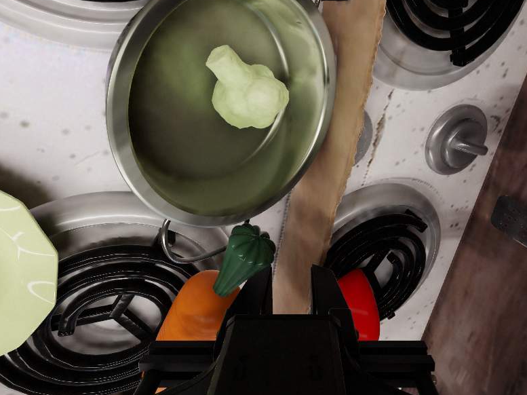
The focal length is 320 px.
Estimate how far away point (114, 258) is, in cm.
14.3
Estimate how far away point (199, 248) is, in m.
0.172
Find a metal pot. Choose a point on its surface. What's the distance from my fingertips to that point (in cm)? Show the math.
Where the fingertips would meet: at (291, 297), depth ≈ 15.1 cm
Metal pot: at (197, 164), depth ≈ 14.0 cm
Ahead = object depth − fingertip depth = 14.0 − 15.1 = -1.1 cm
Right of the fingertips ≈ -4.1 cm
Down from the fingertips ≈ -6.4 cm
Straight-line distance = √(ahead² + right² + down²) = √((-1.1)² + (-4.1)² + (-6.4)²) = 7.7 cm
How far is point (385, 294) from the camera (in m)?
0.233
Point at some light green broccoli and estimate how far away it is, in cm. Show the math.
Location: (236, 91)
Edge pixels: (225, 121), (256, 64)
Size in the image = √((256 − 225)² + (121 − 64)²) = 65 px
Actual size ≈ 2.6 cm
Distance = focal length × actual size ÷ size in the image = 320 × 2.6 ÷ 65 = 12.8 cm
